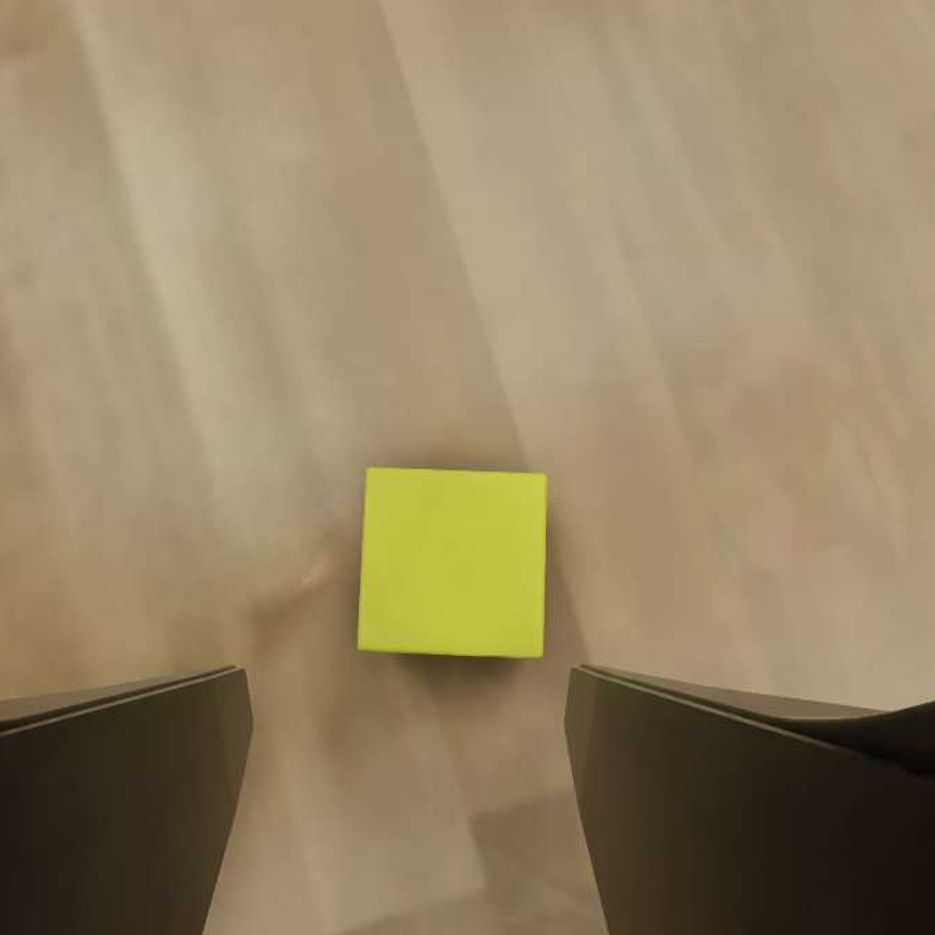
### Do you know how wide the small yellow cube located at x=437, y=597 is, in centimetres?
2.5 centimetres

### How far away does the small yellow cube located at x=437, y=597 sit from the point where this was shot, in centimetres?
12.0 centimetres

